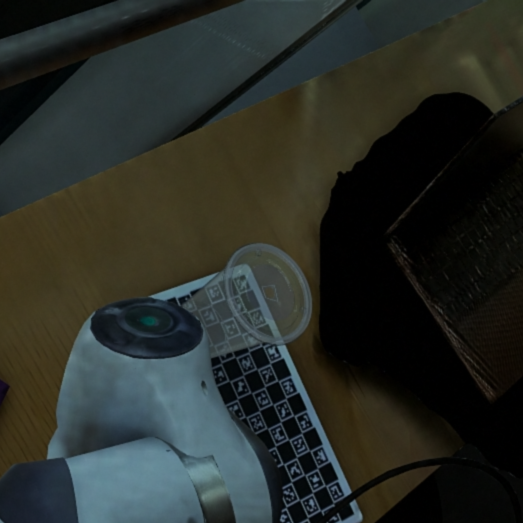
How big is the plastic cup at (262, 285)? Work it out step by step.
Actual size ≈ 10.1 cm
Opposite edges: (243, 246), (291, 342)
Size in the image = √((291 − 243)² + (342 − 246)²) = 107 px
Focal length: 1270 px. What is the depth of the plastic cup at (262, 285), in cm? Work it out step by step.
Distance from the camera = focal length × actual size ÷ size in the image = 1270 × 10.1 ÷ 107 = 119.9 cm
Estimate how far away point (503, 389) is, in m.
1.459
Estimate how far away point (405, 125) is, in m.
1.543
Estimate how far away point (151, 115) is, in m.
1.712
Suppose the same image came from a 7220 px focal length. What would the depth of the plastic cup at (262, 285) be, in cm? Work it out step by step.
Distance from the camera = focal length × actual size ÷ size in the image = 7220 × 10.1 ÷ 107 = 681.5 cm
